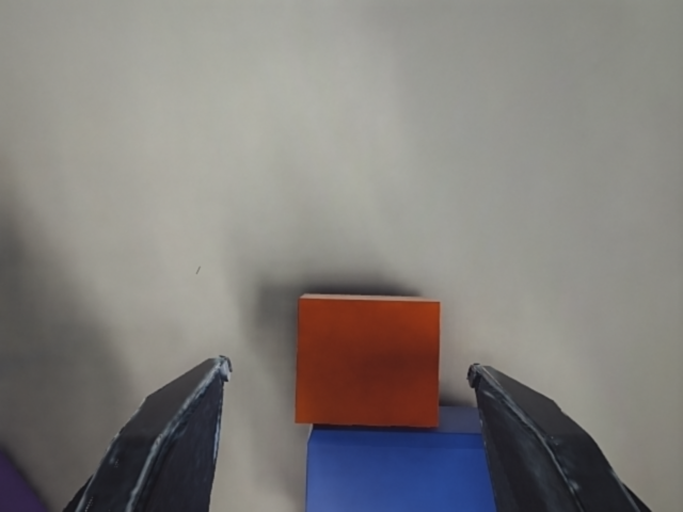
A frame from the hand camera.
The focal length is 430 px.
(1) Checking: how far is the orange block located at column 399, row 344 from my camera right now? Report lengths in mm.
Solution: approx. 95 mm
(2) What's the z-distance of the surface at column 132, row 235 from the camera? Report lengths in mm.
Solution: approx. 110 mm
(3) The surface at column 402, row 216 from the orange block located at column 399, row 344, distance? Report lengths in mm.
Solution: approx. 34 mm
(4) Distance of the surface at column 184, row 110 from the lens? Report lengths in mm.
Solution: approx. 110 mm
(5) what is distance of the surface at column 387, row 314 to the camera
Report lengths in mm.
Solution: approx. 95 mm
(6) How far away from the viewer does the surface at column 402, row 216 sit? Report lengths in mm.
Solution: approx. 110 mm
